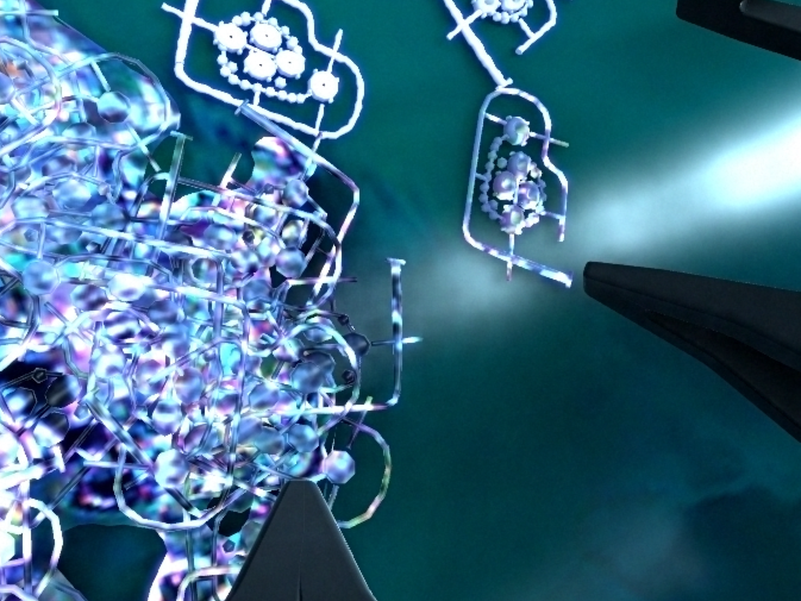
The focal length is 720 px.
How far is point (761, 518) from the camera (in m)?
0.229
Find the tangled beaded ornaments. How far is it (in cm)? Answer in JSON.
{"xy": [308, 371], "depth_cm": 16.2}
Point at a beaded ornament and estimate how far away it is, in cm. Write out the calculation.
Pixel: (517, 168)
Opposite edges: (507, 233), (522, 119)
Apparent span = sqrt((522 - 507)^2 + (233 - 119)^2) = 115 px
Actual span: about 3.4 cm
Distance = focal length * actual span / apparent span = 720 * 3.4 / 115 = 21.3 cm
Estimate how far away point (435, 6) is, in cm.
21.0
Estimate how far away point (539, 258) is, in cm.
21.2
